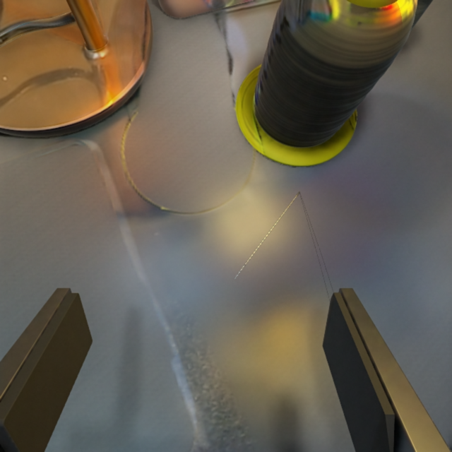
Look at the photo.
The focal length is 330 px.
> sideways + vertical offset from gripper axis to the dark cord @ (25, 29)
10.1cm to the left; 8.5cm up.
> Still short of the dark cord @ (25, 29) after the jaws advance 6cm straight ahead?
Yes.
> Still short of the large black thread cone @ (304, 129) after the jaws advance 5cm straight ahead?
Yes.
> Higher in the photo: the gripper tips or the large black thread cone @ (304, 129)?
The large black thread cone @ (304, 129).
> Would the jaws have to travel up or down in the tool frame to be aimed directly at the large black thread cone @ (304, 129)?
Up.
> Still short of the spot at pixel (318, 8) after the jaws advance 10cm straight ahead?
No.
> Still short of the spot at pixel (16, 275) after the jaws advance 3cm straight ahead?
Yes.
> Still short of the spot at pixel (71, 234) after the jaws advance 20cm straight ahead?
No.
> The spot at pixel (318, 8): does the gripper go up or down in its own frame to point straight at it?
Up.
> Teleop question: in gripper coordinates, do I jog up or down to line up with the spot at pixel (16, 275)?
Down.
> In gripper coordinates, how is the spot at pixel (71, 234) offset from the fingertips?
7.6cm to the left; 1.0cm down; 7.0cm forward.
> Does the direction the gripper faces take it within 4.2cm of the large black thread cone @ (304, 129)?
No.
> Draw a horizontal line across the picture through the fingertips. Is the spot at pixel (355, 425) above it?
No.
